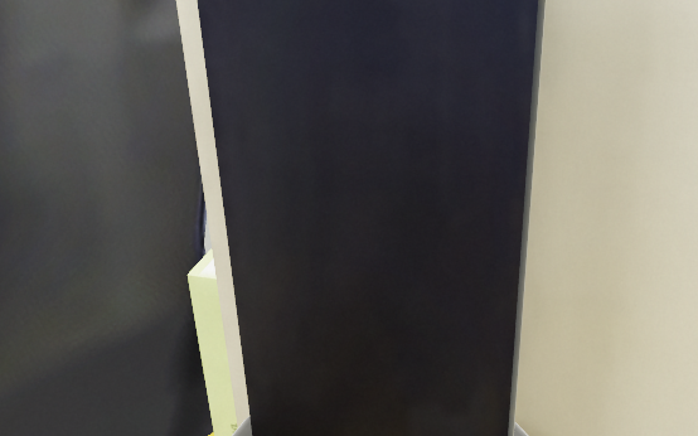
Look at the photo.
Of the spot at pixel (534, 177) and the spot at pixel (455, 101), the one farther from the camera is the spot at pixel (534, 177).
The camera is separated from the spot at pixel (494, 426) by 0.082 m.
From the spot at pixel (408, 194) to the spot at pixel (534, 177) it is 0.038 m.
